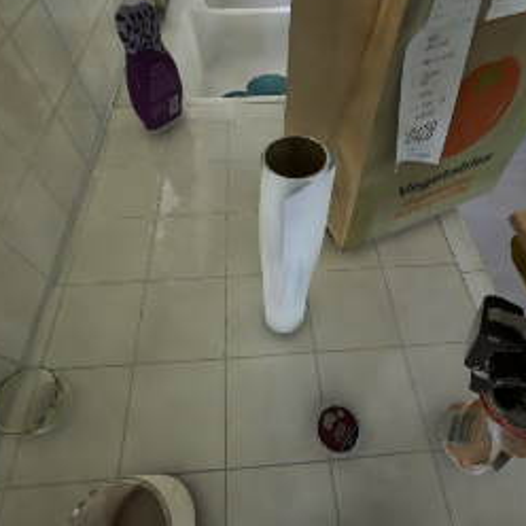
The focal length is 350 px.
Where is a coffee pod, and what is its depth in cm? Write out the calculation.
Position in the image: (329, 431)
Opposite edges: (313, 429), (362, 429)
Size in the image = 362 - 313 = 49 px
Actual size ≈ 4.9 cm
Depth = focal length · actual size / size in the image = 350 · 4.9 / 49 = 35.0 cm
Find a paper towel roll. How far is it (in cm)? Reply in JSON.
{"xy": [300, 208], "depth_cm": 23.6}
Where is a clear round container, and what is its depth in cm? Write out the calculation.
Position in the image: (9, 408)
Opposite edges: (4, 379), (52, 428)
Size in the image = √((52 - 4)² + (428 - 379)²) = 69 px
Actual size ≈ 7.2 cm
Depth = focal length · actual size / size in the image = 350 · 7.2 / 69 = 36.5 cm
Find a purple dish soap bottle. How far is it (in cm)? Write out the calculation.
Position in the image: (143, 30)
Opposite edges: (125, 60), (167, 49)
Size in the image = √((167 - 125)² + (60 - 49)²) = 43 px
Actual size ≈ 6.9 cm
Depth = focal length · actual size / size in the image = 350 · 6.9 / 43 = 56.2 cm
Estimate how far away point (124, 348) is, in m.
0.434
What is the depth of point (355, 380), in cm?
41.6
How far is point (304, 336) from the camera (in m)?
0.446
